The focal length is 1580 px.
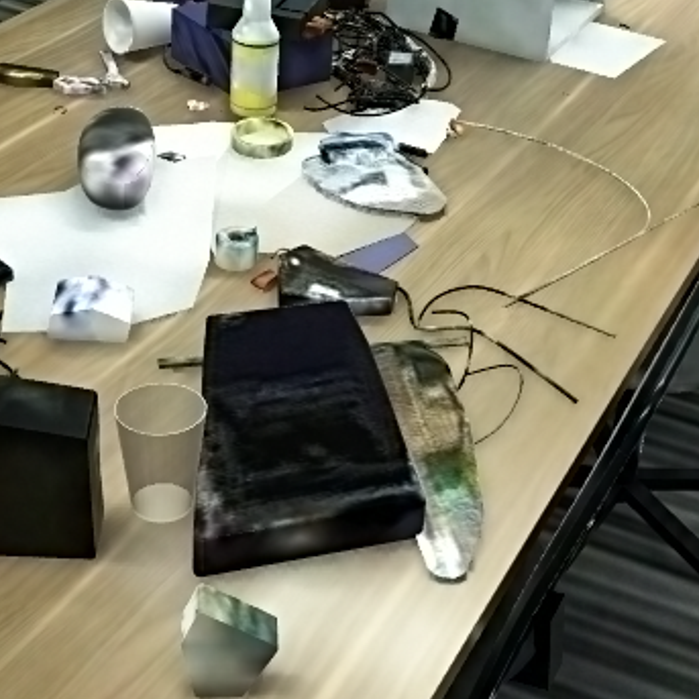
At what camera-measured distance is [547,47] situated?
2582 millimetres

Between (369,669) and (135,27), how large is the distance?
137.9cm

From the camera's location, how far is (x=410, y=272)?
6.444ft

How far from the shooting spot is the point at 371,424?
159.6 centimetres

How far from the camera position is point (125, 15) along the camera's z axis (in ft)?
8.28

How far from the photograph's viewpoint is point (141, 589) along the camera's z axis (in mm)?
1437

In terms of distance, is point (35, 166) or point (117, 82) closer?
point (35, 166)

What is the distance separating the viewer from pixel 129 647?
137.5cm

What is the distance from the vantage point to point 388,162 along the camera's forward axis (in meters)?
2.20

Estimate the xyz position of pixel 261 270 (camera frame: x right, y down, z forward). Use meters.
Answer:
(-0.108, -0.098, 1.945)

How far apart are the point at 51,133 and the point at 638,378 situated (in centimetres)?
90.0

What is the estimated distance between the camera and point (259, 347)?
1.71m

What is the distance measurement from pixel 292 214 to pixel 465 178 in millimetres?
280

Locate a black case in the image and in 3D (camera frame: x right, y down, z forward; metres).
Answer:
(274, 431), at (-0.075, 0.081, 1.575)

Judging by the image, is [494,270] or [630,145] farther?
[630,145]

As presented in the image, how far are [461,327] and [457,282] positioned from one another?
11.5 centimetres

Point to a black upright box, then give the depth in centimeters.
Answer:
[54, 428], 139.6 centimeters

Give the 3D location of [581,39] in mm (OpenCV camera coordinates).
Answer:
(401, -535, 2693)

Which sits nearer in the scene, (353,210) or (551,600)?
(551,600)
